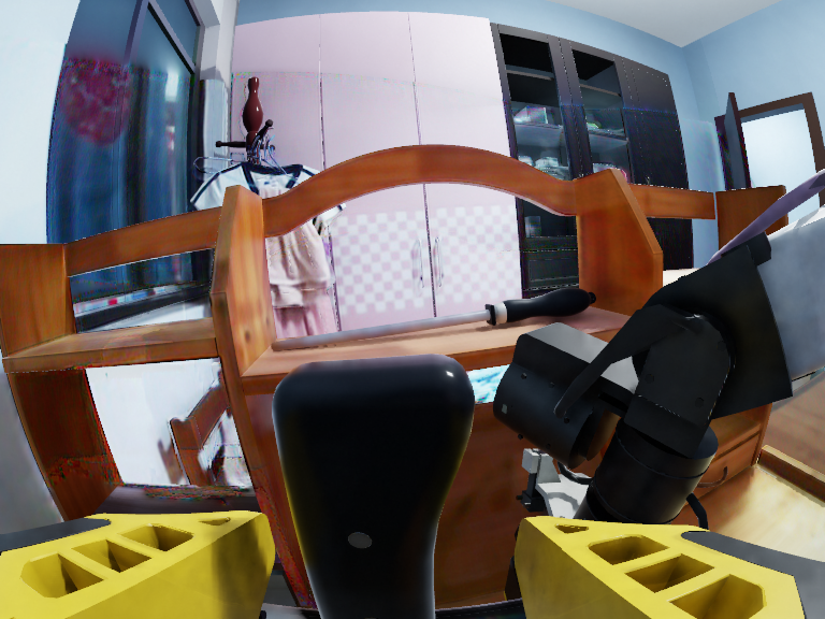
Query: Quick sanity check: is the spot at (491, 316) closer than 20 inches to the end effector tips? Answer yes or no.
Result: yes
Query: Tell me whether the silver honing rod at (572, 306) is above or below the gripper axis in the wrist view, and how far.
Result: 0.8 inches up
Query: Would the jaws have to travel up or down in the wrist-cam image to be aimed directly at the spot at (718, 283)?
Result: up
